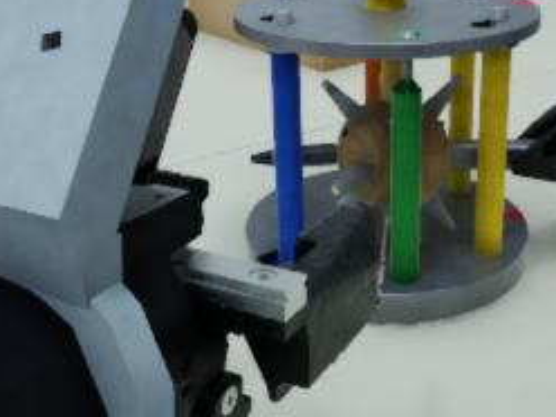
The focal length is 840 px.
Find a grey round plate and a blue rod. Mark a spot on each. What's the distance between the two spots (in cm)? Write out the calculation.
Grey round plate: at (368, 32), depth ≈ 32.4 cm
Blue rod: at (290, 196), depth ≈ 35.8 cm
Difference in the image plane ≈ 7.5 cm
Depth difference = 35.8 - 32.4 = 3.4 cm
Total distance = sqrt(difference in the image plane^2 + depth difference^2) = sqrt(7.5^2 + 3.4^2) = 8.2 cm
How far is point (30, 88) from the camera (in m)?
0.15
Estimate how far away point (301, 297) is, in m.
0.17
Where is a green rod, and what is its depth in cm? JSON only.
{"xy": [409, 124], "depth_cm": 32.5}
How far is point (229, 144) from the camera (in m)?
0.54
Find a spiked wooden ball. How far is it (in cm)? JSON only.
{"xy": [377, 113], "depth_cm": 36.4}
